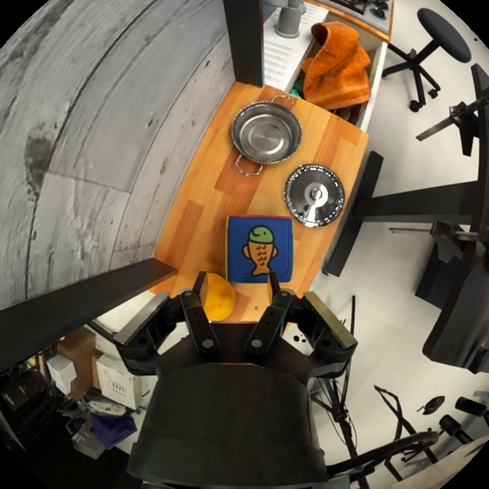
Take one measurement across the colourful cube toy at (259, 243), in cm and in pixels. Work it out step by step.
Real size ≈ 7.6 cm
Edges: (259, 214), (259, 283)
Size in the image = 283 - 214 = 69 px
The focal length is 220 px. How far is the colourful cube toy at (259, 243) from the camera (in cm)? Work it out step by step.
Depth = focal length · real size / size in the image = 220 · 7.6 / 69 = 24.2 cm
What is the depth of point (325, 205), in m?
0.305
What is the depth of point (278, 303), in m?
0.142
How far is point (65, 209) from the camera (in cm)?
11.8
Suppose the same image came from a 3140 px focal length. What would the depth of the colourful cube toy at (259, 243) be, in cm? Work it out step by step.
Depth = focal length · real size / size in the image = 3140 · 7.6 / 69 = 345.9 cm
